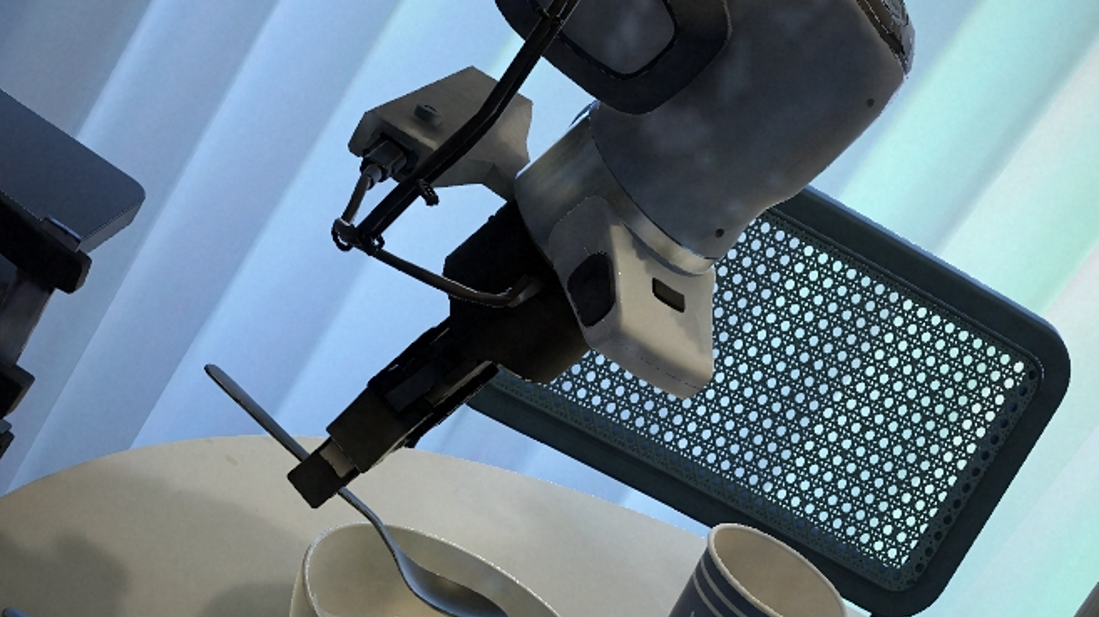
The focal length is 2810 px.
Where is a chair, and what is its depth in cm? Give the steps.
Position in the image: (514, 393)
Edge pixels: (699, 523), (862, 214)
Apparent size = sqrt((862 - 699)**2 + (523 - 214)**2) = 349 px
Physical size ~ 27.0 cm
Distance from the camera = focal length * physical size / apparent size = 2810 * 27.0 / 349 = 217.4 cm
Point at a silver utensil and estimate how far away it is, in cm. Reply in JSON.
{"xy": [469, 606], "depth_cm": 132.9}
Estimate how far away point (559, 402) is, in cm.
215.3
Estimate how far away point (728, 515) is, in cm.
220.3
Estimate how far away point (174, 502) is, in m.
1.466
